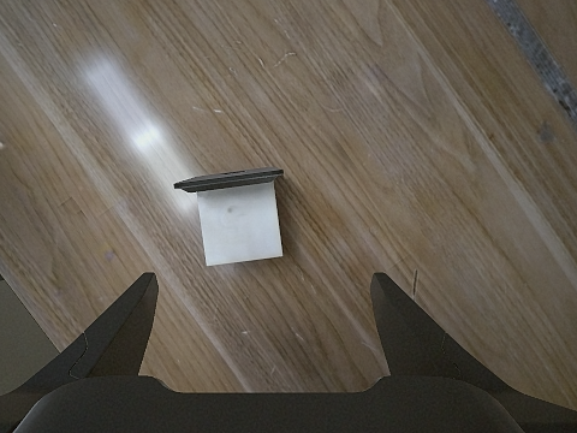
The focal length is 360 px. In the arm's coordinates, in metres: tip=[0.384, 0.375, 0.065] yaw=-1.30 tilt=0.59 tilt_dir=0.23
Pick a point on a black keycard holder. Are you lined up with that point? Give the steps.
Black keycard holder: at (186, 185)
Going straight down, the gripper lands at: (260, 248)
Gap right in the image ≈ -0.041 m
Gap up in the image ≈ 0.042 m
Image right, in the arm's axes = (cos(yaw), sin(yaw)) = (cos(-1.30), sin(-1.30)) = (0.267, -0.964)
Image up, in the arm's axes = (-sin(yaw), cos(yaw)) = (0.964, 0.267)
Move = gap right × image right + gap up × image up = -0.041 × (0.267, -0.964) + 0.042 × (0.964, 0.267) = (0.030, 0.051) m
New position = tip + move = (0.384, 0.375) + (0.030, 0.051) = (0.414, 0.426) m
Length of the move = √(0.030² + 0.051²) = 0.059 m
Lined up (within 0.02 m)? 0.059 ≥ 0.02, so no
